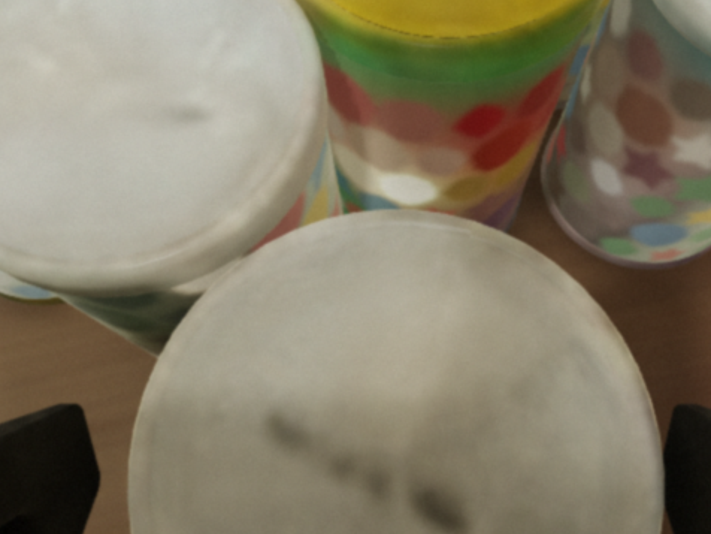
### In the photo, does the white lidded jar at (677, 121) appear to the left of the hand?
No.

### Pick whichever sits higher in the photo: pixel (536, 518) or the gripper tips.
The gripper tips.

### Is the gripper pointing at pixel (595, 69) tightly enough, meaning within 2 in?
No.

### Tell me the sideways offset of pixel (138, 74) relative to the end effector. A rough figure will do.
4 cm left.

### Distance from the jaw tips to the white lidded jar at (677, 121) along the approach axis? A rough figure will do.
Around 6 cm.

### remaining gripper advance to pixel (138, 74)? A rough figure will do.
Around 3 cm.

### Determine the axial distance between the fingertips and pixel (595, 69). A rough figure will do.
Around 8 cm.

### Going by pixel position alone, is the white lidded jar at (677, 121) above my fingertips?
Yes.

